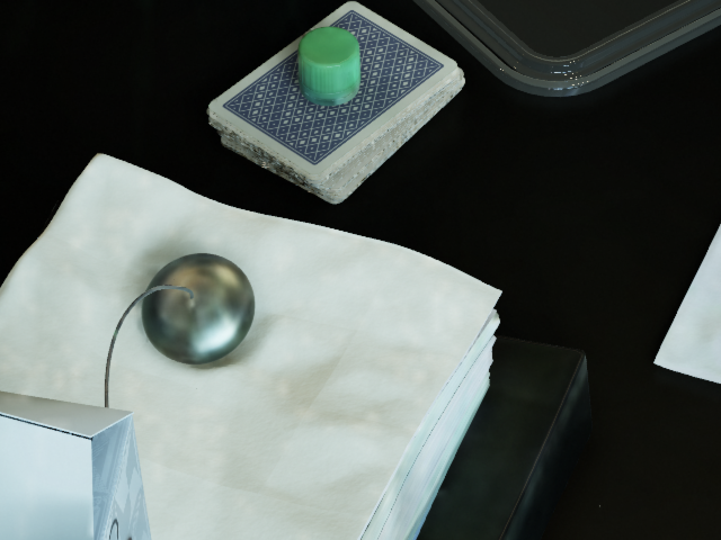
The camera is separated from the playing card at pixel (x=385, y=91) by 132 cm.
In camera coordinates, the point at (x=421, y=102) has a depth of 132 cm.
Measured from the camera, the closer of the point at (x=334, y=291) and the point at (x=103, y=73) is the point at (x=334, y=291).
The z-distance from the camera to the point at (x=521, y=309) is 126 cm.
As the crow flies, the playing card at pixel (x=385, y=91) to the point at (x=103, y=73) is 12 cm.
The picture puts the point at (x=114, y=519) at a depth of 83 cm.
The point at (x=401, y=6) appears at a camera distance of 138 cm.
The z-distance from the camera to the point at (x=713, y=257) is 127 cm.
